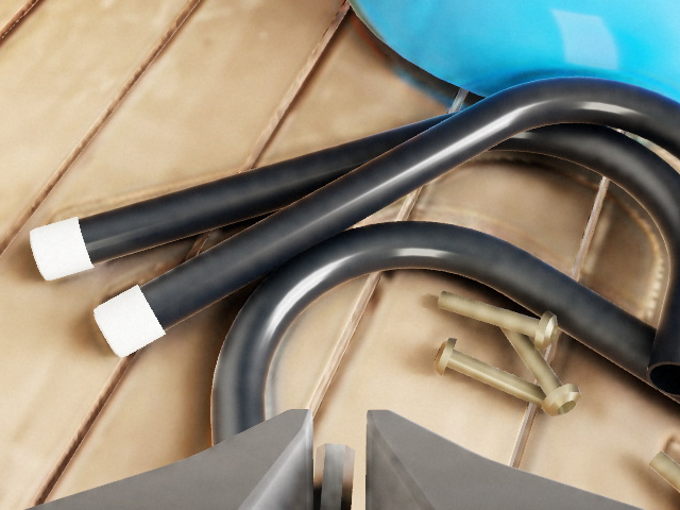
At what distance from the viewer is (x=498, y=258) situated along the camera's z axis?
0.741 feet

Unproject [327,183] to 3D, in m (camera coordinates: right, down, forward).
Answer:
(-0.003, -0.020, 0.242)

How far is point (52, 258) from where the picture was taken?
0.737 feet

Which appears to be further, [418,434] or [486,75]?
[486,75]

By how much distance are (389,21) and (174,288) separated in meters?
0.113

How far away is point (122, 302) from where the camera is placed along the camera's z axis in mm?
215

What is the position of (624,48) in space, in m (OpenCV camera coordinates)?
(0.081, -0.059, 0.248)

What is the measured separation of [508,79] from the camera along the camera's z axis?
0.258 m

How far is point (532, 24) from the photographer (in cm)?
24.8

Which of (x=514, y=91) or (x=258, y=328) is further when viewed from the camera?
(x=514, y=91)

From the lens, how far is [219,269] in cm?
21.9

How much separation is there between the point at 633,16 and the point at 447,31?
53 mm

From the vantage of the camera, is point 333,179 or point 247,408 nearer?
point 247,408

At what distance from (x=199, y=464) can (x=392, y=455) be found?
0.014 metres

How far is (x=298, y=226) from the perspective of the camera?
8.79 inches

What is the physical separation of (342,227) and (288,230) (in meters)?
0.015

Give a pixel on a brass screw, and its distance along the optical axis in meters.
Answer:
[464, 361], 0.215 meters

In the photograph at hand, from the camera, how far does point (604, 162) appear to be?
24.4 cm
